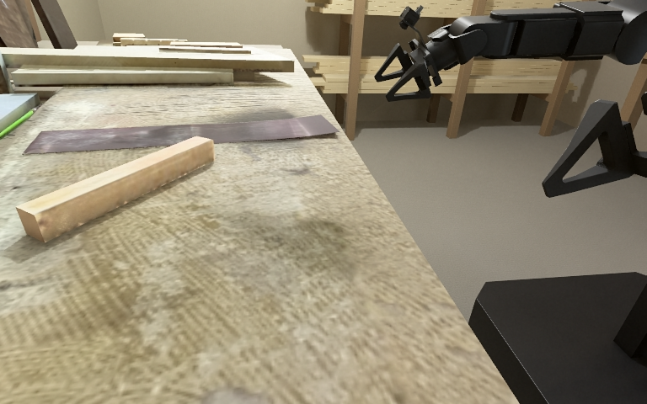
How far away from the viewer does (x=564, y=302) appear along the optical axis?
1.024m

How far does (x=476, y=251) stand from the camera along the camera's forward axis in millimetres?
1651

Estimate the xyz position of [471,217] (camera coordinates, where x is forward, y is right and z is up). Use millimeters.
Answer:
(1899, 729, -77)

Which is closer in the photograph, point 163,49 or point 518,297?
point 163,49

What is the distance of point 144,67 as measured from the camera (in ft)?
2.616

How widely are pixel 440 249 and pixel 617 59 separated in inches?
40.93

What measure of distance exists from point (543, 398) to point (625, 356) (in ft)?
0.871

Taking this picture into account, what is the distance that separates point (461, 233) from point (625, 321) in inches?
35.34

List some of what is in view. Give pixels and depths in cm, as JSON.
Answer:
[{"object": "wide cream board", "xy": [262, 58], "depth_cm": 83.7}, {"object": "purple sandpaper strip", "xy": [302, 125], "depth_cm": 59.4}, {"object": "pale wooden stick", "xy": [83, 209], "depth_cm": 33.7}, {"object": "narrow cream board", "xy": [134, 75], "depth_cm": 77.4}, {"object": "pale wood slat", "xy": [163, 48], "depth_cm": 83.7}]

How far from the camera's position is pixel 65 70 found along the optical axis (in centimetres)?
77.2

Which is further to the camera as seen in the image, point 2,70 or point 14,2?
point 14,2

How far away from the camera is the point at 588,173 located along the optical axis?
306 millimetres

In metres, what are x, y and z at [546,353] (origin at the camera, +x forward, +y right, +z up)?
(0.876, 0.507, -0.344)

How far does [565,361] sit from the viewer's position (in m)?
0.858

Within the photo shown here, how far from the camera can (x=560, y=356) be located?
86.9cm

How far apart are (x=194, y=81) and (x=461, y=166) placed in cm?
201.7

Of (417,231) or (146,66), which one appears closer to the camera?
(146,66)

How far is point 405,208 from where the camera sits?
1.953 meters
